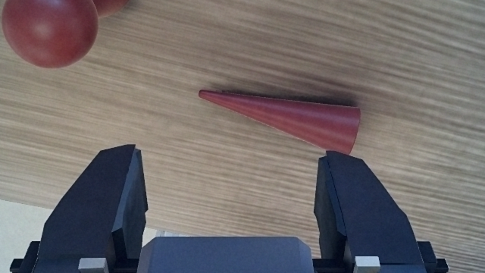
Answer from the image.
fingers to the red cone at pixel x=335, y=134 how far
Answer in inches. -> 4.0 inches
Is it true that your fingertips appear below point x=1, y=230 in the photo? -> No
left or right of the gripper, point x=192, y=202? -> Left
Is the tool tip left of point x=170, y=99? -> No
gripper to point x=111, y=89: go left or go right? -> Left
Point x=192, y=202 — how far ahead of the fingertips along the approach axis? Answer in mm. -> 105 millimetres
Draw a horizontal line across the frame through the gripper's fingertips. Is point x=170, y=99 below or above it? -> Above
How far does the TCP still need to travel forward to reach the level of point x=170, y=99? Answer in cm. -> 10.5 centimetres
